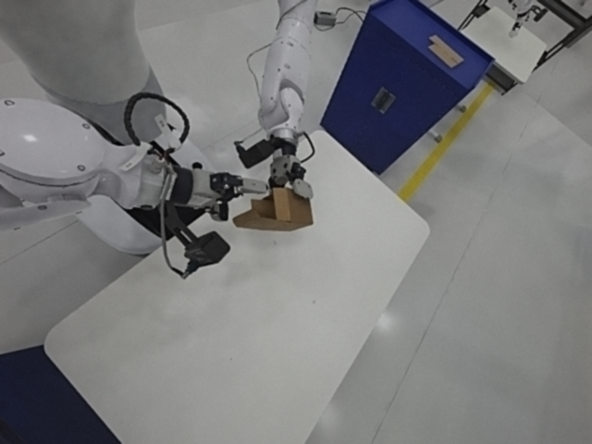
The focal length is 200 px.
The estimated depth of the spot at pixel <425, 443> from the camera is 115 cm.
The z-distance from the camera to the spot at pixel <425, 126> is 119 cm.
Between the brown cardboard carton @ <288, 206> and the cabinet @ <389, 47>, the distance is 120 cm.
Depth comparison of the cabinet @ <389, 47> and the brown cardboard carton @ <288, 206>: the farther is the cabinet.
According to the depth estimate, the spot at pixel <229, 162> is 148 cm from the camera.
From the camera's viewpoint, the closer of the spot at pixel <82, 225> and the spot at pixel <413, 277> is the spot at pixel <82, 225>.
